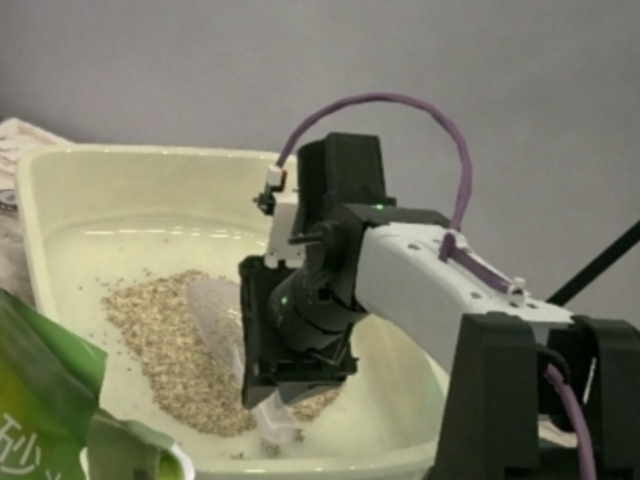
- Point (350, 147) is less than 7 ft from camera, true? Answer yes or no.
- yes
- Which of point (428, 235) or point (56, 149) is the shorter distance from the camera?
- point (428, 235)
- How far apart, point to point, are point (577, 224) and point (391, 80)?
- 0.8 ft
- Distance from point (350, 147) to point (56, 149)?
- 1.5 ft
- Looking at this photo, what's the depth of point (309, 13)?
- 4.5 ft
